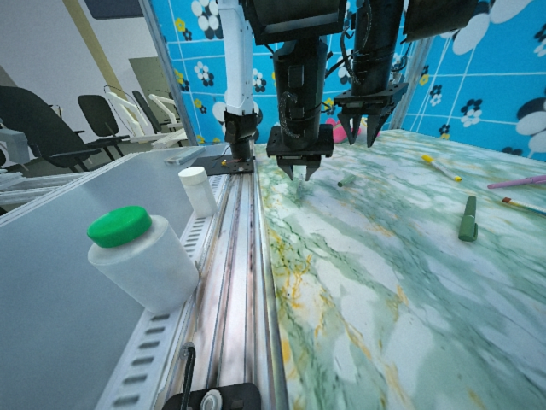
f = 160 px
Between point (41, 394) and the grey case at pixel (179, 160), the greater distance from the camera belongs to the grey case at pixel (179, 160).
Between point (237, 171) and point (355, 39), the lens is nearest to point (355, 39).
The distance of the dark green pen cap at pixel (468, 229) from the white bottle at pixel (202, 196) is about 0.400 m.
The z-distance from the camera to the dark green pen cap at pixel (468, 229) is 0.217 m.
The estimated depth of the white bottle at pixel (202, 196) from the camera is 0.276 m.
The distance from the camera to point (281, 86) is 0.177 m.
